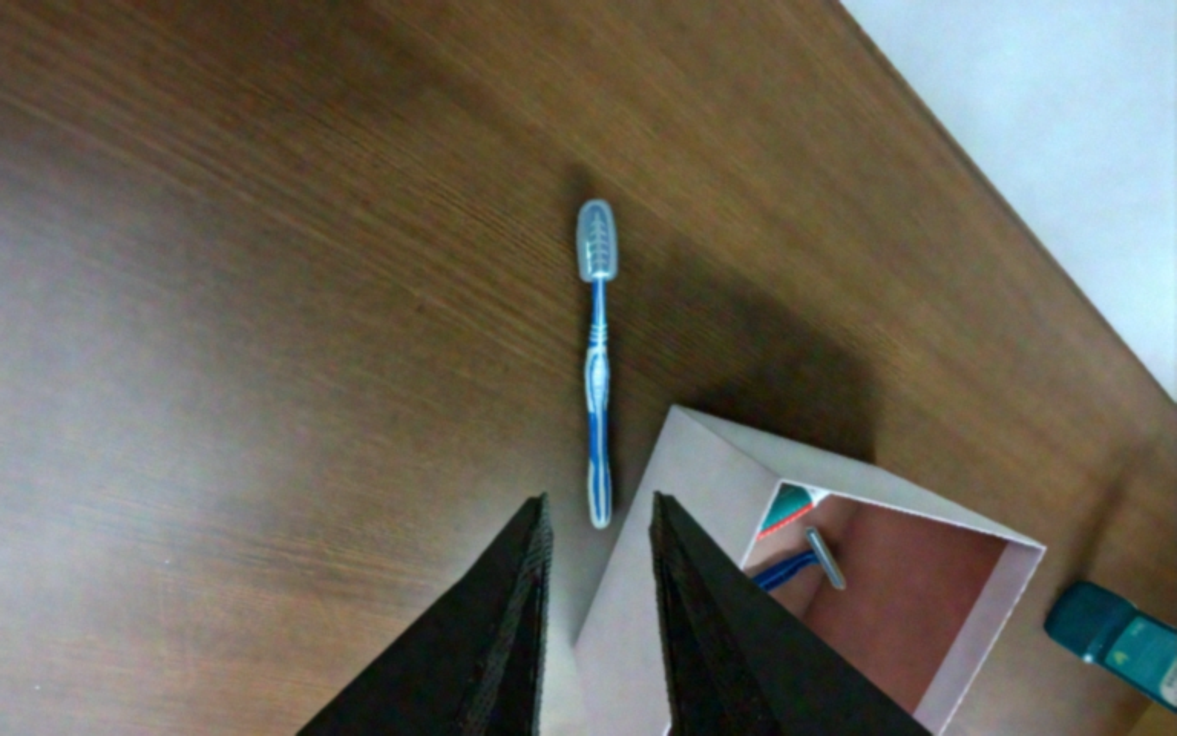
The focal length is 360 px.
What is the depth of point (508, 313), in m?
0.192
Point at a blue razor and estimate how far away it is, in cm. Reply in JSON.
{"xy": [779, 574], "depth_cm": 26.7}
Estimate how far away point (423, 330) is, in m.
0.184
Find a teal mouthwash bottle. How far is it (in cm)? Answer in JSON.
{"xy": [1105, 643], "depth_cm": 35.9}
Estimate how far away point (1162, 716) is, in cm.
51.4
